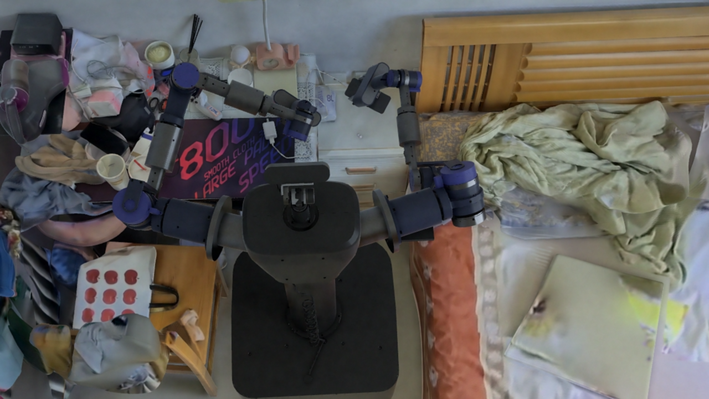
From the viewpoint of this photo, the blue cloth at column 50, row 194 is 2.60 metres away.
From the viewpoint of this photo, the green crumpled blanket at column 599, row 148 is 2.86 metres away.
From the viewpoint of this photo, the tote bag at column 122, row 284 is 2.82 metres away.
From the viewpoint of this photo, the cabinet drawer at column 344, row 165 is 3.01 metres away.
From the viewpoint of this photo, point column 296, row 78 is 2.83 metres away.
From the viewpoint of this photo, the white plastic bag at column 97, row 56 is 2.67 metres away.
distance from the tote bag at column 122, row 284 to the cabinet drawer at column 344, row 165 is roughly 0.90 metres
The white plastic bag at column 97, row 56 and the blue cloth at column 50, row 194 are 0.48 metres apart.
